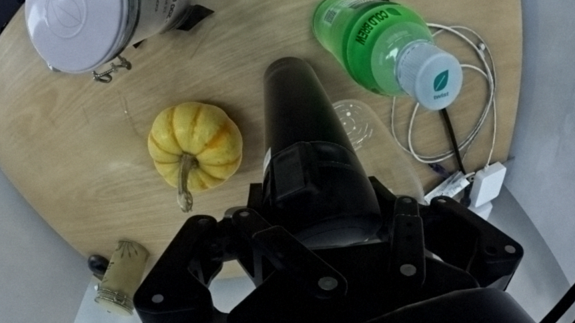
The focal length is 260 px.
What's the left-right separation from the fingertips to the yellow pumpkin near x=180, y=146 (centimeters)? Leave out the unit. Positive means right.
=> -13.2
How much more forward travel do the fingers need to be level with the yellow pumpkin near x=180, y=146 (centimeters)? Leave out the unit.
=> 12.9
